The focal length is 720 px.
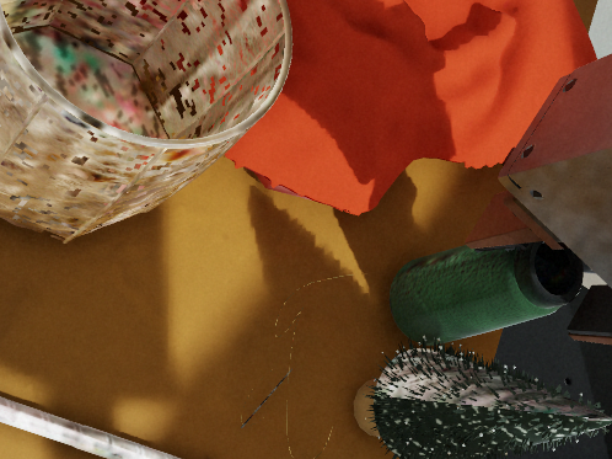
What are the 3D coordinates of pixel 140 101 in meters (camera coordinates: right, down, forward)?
(-0.073, -0.056, 0.346)

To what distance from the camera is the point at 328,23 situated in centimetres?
32.9

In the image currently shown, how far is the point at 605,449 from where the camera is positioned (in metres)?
0.906

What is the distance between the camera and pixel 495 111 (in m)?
0.384

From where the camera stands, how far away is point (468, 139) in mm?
383

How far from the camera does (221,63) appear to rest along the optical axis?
29.2 centimetres

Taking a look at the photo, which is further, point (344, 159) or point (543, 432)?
point (344, 159)

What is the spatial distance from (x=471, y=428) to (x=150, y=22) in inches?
8.23

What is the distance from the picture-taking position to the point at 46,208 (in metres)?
0.279

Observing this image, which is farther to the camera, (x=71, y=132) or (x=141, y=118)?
(x=141, y=118)

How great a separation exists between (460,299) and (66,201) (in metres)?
0.167

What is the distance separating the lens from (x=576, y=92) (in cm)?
21.0

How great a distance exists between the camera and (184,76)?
0.319 metres

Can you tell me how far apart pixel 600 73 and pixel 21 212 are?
21.5 cm

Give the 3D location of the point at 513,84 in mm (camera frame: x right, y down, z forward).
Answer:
(111, -77, 384)

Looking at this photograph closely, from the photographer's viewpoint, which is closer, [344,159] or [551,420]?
[551,420]

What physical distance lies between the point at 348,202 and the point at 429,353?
0.269 ft
